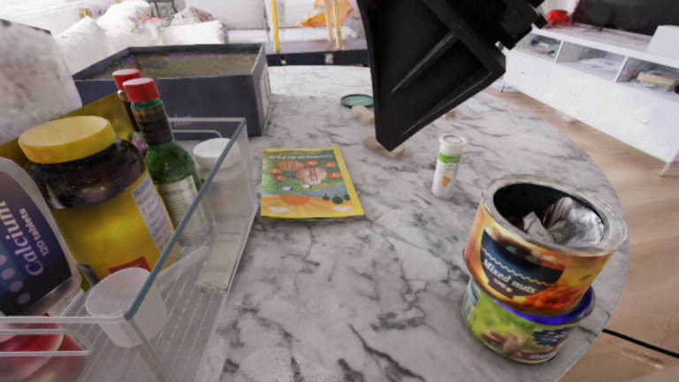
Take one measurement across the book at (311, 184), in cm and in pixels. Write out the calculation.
Physical size ≈ 12.9 cm
Endpoints: (261, 185), (352, 184)
Size in the image = √((352 - 261)² + (185 - 184)²) = 91 px
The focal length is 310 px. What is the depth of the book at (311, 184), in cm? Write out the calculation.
Distance = focal length × physical size / size in the image = 310 × 12.9 / 91 = 43.9 cm
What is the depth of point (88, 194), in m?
0.230
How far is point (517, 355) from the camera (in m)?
0.253
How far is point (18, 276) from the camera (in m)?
0.204
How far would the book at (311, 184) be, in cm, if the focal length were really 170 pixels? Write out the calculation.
Distance = focal length × physical size / size in the image = 170 × 12.9 / 91 = 24.1 cm
